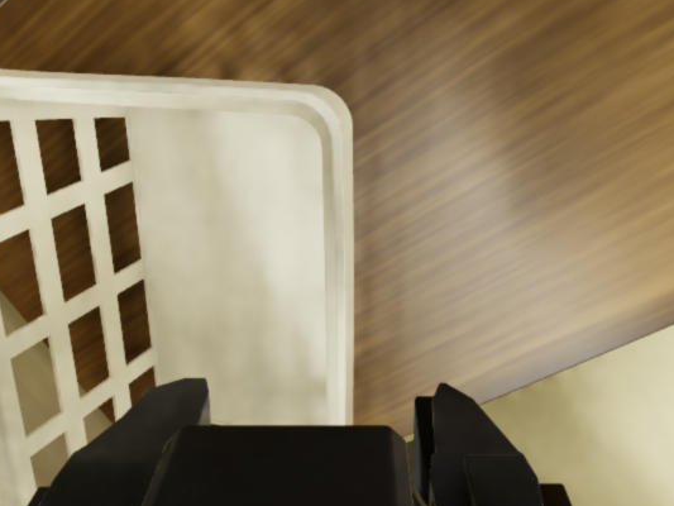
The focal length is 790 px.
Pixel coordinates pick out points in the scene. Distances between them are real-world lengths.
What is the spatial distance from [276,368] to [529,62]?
11.8 centimetres

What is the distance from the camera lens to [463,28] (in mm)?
185

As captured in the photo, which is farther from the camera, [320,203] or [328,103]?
[320,203]

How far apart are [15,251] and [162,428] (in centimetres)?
14.0

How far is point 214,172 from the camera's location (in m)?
0.219

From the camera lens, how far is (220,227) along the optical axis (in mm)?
226

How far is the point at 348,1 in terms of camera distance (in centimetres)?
19.0

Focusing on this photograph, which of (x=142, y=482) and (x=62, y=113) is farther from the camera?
(x=62, y=113)

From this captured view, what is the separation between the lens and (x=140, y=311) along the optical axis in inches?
9.84

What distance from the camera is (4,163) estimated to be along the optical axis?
9.43 inches

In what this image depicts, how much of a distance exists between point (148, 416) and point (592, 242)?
118 millimetres

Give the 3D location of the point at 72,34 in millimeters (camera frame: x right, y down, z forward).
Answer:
(-72, -60, 214)

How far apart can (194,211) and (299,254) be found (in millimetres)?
33

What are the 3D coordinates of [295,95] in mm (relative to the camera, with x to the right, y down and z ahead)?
(-7, -28, 137)

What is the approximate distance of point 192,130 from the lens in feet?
0.705

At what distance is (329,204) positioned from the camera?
153 millimetres

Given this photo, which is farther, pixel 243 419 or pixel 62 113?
pixel 243 419

